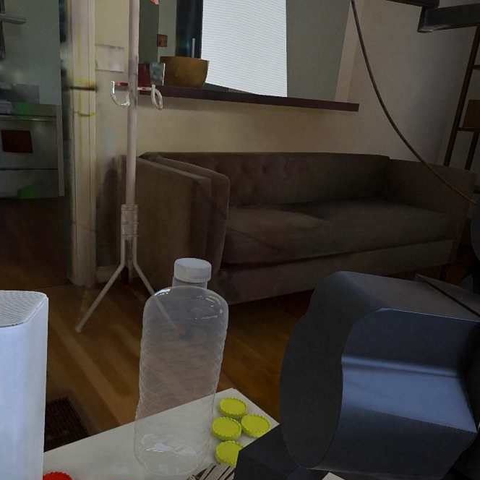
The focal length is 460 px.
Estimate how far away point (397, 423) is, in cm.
14.8
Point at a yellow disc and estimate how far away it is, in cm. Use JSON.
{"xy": [253, 425], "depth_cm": 48.8}
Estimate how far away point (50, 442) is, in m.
1.348
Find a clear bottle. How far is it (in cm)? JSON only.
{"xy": [168, 450], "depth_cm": 40.0}
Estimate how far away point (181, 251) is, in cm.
188.3
